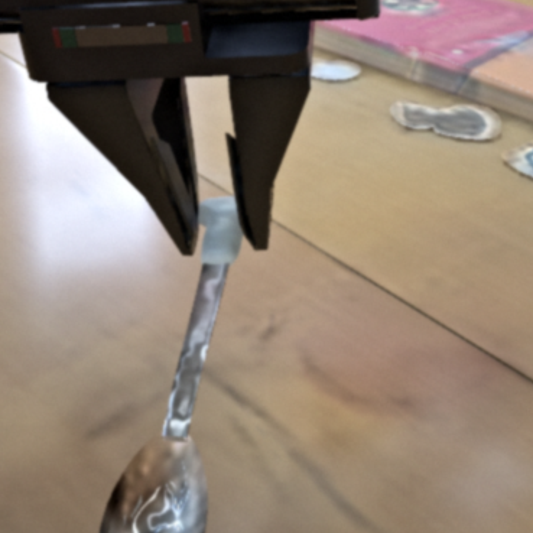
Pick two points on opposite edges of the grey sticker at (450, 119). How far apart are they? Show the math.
True size ~ 6.5 cm
Edge pixels: (393, 116), (501, 123)
Apparent size = sqrt((501 - 393)**2 + (123 - 116)**2) = 108 px
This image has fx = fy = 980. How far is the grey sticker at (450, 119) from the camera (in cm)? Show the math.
Depth = focal length * true size / apparent size = 980 * 6.5 / 108 = 59.0 cm
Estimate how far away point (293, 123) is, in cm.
25.3
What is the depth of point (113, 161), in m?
0.27
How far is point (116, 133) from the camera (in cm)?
25.7
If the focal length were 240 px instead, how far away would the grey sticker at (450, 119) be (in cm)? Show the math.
Depth = focal length * true size / apparent size = 240 * 6.5 / 108 = 14.4 cm
